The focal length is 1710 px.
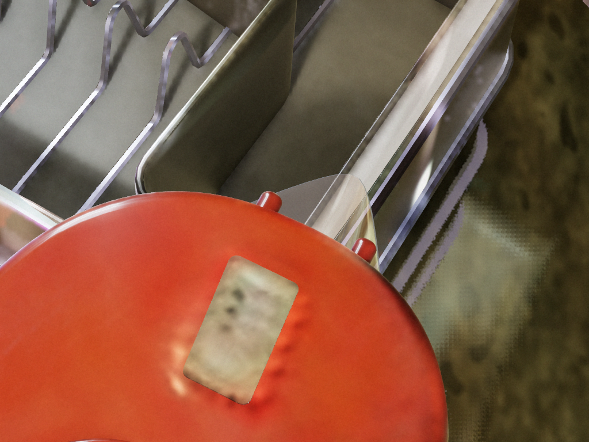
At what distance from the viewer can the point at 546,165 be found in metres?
0.769

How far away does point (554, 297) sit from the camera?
739 mm

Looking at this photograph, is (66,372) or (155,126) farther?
(155,126)

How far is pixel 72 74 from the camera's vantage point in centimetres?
72.8

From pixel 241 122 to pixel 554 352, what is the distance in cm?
16.8

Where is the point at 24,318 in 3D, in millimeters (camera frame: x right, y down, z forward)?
(-69, 25, 438)

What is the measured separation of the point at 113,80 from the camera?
72.8 centimetres

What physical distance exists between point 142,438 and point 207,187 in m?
0.274

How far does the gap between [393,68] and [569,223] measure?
0.104 metres

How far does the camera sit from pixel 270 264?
1.469 feet

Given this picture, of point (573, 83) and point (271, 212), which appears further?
point (573, 83)

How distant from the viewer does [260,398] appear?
429mm

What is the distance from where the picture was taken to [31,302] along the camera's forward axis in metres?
0.440

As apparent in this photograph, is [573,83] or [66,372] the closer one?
[66,372]

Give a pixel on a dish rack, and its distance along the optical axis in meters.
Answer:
[406, 167], 0.634 meters

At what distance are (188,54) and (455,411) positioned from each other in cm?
18.6

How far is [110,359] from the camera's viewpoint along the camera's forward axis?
432 millimetres

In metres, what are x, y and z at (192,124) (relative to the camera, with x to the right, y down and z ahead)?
(-0.037, -0.035, 0.628)
